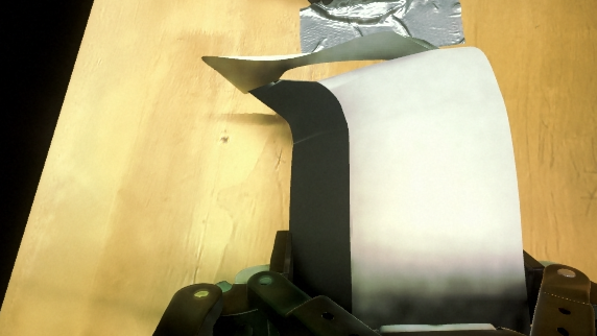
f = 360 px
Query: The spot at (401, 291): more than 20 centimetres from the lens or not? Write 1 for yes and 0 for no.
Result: 0
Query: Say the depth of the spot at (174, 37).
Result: 30.9 centimetres
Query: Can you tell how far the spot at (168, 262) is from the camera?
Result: 26.3 centimetres
